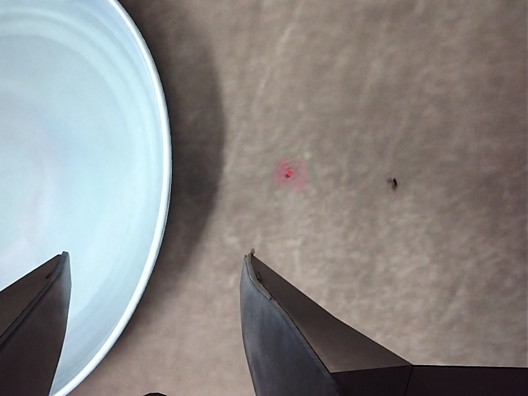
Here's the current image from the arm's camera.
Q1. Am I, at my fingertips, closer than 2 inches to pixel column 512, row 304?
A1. Nope.

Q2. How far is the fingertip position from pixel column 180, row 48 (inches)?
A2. 4.6 inches.

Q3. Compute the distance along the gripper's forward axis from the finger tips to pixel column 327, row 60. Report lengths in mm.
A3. 80 millimetres.

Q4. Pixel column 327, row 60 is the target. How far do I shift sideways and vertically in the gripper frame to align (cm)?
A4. Right by 6.2 centimetres, up by 3.7 centimetres.

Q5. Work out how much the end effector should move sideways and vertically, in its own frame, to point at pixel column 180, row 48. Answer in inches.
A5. Right by 0.4 inches, up by 1.5 inches.

